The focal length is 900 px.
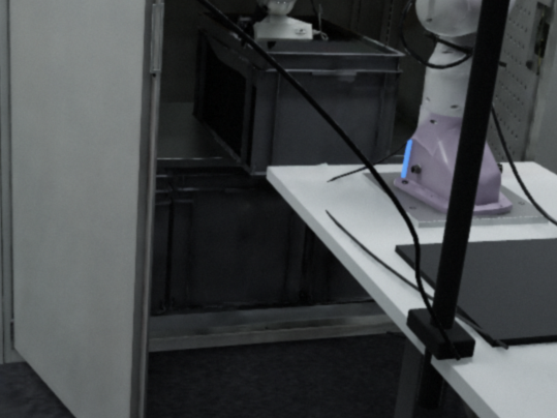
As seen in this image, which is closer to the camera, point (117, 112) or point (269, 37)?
point (117, 112)

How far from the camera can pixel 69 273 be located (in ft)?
6.597

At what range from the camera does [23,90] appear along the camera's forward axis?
207.0cm

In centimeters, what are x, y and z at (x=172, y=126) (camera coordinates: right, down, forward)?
(-31.4, -24.2, 265.2)

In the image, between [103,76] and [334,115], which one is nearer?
[103,76]

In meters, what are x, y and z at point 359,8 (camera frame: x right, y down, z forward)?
(0.272, -0.674, 3.020)

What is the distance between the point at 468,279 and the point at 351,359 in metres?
1.338

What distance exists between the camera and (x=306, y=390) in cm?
239.8

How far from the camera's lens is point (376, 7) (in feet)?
9.961

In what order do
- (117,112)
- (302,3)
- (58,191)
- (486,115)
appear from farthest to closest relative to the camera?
(302,3)
(58,191)
(117,112)
(486,115)

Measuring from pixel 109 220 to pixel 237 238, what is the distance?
76.2 cm

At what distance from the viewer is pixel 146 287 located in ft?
5.804

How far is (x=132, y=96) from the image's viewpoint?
1.658 metres

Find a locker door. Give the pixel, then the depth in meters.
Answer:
(83, 191), 1.891 meters

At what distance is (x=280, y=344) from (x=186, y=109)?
2.638 ft

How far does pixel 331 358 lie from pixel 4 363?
0.893 m

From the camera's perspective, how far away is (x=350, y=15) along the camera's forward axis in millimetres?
3024

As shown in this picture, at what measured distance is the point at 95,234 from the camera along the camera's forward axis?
1.873m
